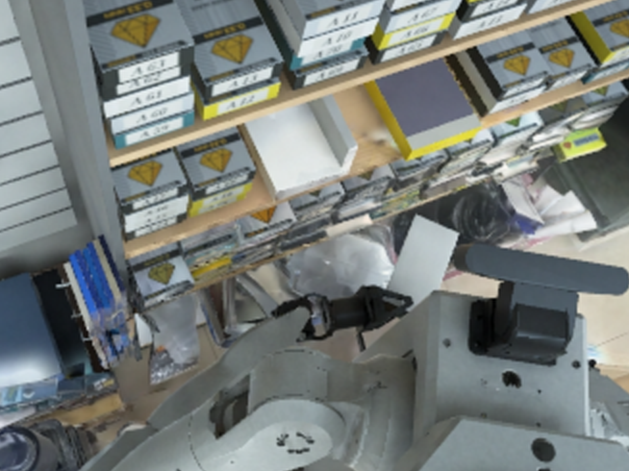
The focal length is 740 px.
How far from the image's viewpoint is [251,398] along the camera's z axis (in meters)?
0.90

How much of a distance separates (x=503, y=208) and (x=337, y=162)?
67.4 cm

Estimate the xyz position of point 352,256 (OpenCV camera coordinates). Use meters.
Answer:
(0.082, 0.047, 1.670)

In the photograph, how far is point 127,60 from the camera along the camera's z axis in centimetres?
69.7

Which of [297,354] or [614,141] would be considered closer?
[297,354]

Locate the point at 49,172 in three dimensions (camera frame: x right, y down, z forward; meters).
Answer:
(-0.507, -0.122, 1.367)

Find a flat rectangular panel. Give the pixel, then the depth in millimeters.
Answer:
(437, 248), 1443 millimeters

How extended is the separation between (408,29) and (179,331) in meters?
0.98

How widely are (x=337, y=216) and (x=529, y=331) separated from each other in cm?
63.9

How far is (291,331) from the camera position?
1.28m

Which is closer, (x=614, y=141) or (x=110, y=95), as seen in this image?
(x=110, y=95)

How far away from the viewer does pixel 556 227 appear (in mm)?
1788

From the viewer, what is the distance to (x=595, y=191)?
2097 millimetres

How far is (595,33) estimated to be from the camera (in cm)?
131.7

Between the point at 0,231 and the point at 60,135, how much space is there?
328 millimetres

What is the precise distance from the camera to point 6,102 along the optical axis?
3.653 feet

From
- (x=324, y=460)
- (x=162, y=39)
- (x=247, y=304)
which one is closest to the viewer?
(x=162, y=39)

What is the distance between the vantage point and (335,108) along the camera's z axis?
3.829ft
